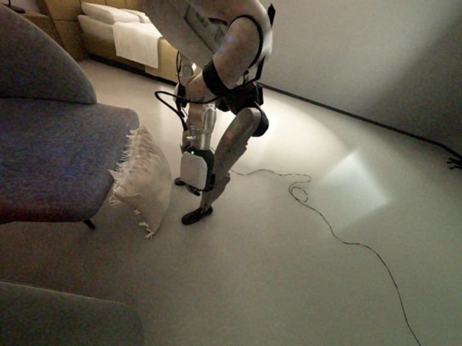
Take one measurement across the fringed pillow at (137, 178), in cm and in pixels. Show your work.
Real size ≈ 27.5 cm
Edges: (116, 168), (170, 194)
Size in the image = √((170 - 116)² + (194 - 168)²) = 60 px
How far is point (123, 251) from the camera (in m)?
0.71
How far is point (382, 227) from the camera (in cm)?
127.5
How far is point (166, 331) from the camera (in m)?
0.58
